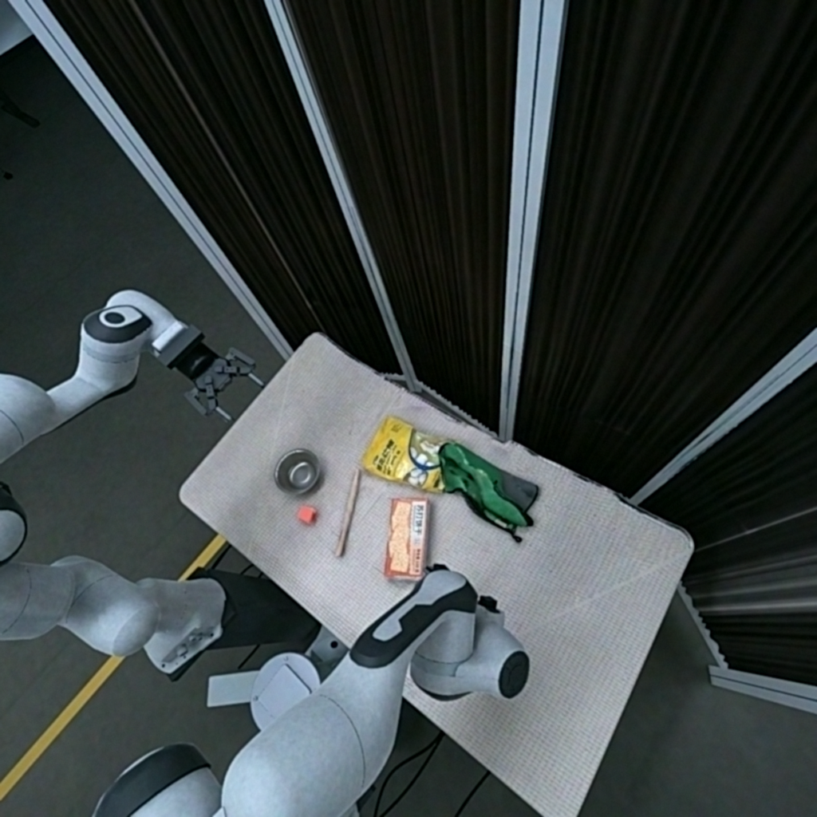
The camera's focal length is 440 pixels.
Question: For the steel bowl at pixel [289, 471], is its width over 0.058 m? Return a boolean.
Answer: true

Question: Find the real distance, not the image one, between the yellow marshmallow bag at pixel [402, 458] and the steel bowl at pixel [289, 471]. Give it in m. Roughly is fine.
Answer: 0.3 m

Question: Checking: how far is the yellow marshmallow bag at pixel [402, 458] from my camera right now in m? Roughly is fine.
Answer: 1.2 m

